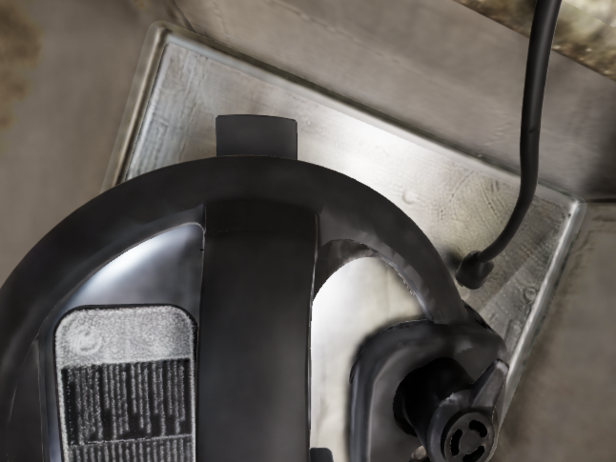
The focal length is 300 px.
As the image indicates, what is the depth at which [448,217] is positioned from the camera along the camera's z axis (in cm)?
26.5

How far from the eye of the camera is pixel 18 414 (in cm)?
10.6

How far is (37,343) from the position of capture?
4.13 inches

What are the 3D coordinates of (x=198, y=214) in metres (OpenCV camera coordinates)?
(-0.039, -0.006, 0.109)

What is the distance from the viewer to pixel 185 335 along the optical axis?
113mm

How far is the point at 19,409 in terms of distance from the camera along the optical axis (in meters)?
0.106

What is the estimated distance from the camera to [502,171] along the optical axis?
26.2 cm

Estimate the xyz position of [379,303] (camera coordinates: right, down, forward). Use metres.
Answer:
(0.031, 0.031, 0.129)

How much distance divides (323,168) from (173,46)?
178mm

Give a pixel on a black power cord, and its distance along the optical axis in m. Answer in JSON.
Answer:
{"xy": [480, 260], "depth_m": 0.226}

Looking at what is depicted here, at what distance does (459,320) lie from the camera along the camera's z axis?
0.471ft

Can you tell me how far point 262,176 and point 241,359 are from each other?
6.8cm

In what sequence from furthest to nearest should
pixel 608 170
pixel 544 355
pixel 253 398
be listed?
pixel 544 355 → pixel 608 170 → pixel 253 398

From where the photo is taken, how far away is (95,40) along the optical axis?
6.58 inches

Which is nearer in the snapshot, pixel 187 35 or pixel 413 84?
pixel 413 84

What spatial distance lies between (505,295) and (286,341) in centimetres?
28.0

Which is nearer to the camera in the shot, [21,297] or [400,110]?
[21,297]

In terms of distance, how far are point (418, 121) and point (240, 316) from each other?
0.211 metres
